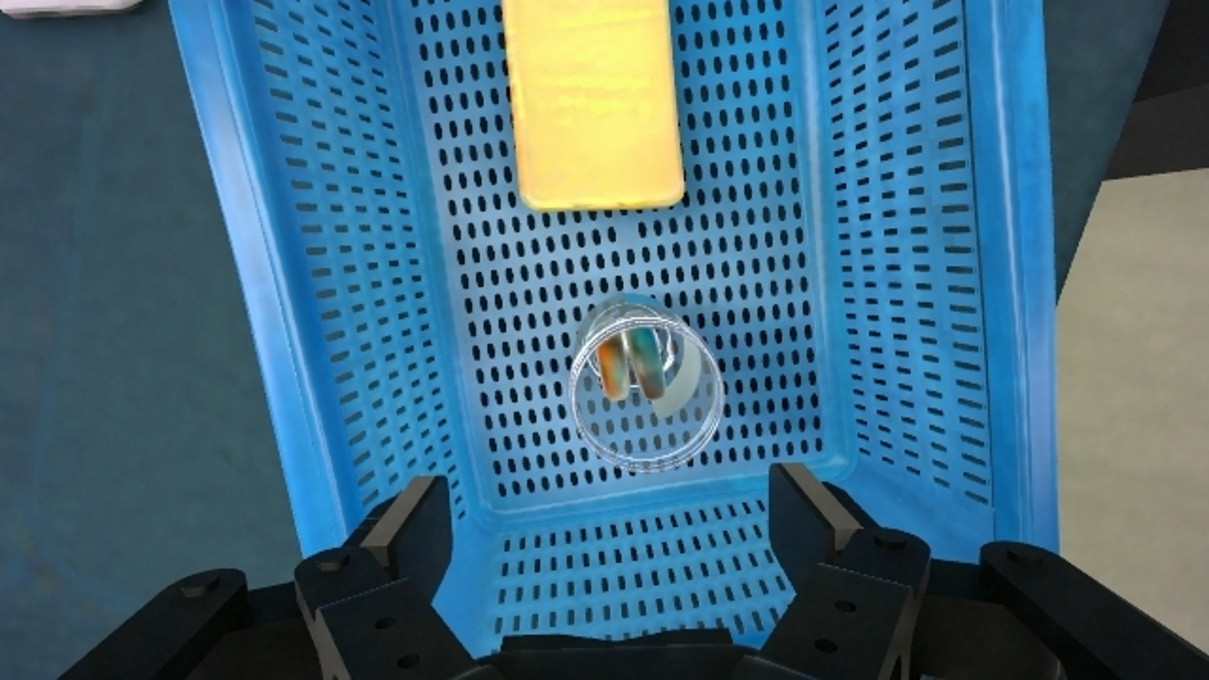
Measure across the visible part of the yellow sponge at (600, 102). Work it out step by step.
Actual size ~ 7.0 cm
Opposite edges: (511, 110), (676, 96)
Size in pixels = sqrt((676 - 511)**2 + (110 - 96)**2) = 166 px
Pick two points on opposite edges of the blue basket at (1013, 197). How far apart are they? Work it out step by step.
Actual size ~ 26.9 cm
Opposite edges: (251, 330), (1055, 317)
Size in pixels = sqrt((1055 - 251)**2 + (330 - 317)**2) = 804 px
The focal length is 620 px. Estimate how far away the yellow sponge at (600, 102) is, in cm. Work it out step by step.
Distance = focal length * actual size / size in pixels = 620 * 7.0 / 166 = 26.1 cm
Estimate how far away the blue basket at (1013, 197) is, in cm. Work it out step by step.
Distance = focal length * actual size / size in pixels = 620 * 26.9 / 804 = 20.7 cm
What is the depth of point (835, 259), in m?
0.296
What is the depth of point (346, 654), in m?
0.072
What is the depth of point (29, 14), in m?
0.275
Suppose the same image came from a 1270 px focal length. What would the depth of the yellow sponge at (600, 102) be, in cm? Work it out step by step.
Distance = focal length * actual size / size in pixels = 1270 * 7.0 / 166 = 53.6 cm
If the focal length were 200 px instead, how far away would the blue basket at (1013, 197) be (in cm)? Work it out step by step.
Distance = focal length * actual size / size in pixels = 200 * 26.9 / 804 = 6.7 cm
